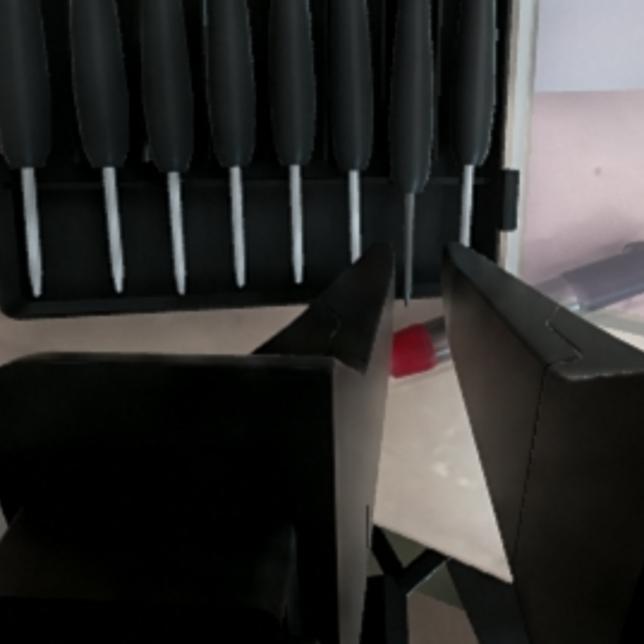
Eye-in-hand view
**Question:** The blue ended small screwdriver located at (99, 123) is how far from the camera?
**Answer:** ~10.1 cm

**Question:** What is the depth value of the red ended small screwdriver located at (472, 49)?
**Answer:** ~10.2 cm

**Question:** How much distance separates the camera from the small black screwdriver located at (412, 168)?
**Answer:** ~11.0 cm

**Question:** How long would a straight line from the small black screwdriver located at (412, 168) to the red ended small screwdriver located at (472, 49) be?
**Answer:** ~3.2 cm

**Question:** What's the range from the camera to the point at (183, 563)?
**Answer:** ~4.5 cm

